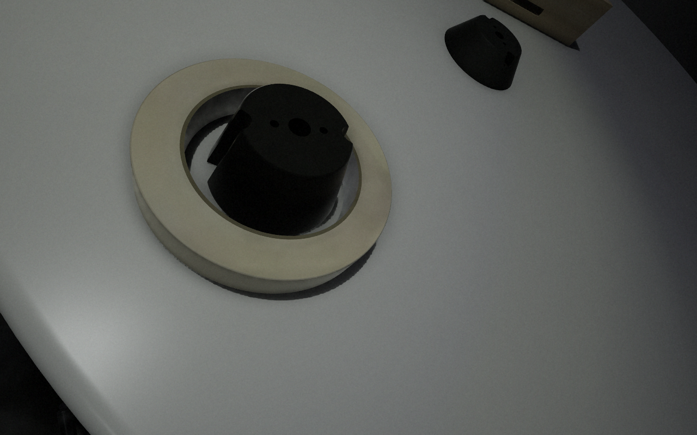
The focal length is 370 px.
The camera sees the cream white masking tape at (x=157, y=175) at a depth of 134mm.
The estimated depth of the spot at pixel (x=459, y=174) from the camera is 238mm.
As for the spot at pixel (x=326, y=69) and the spot at pixel (x=603, y=110), the farther away is the spot at pixel (x=603, y=110).
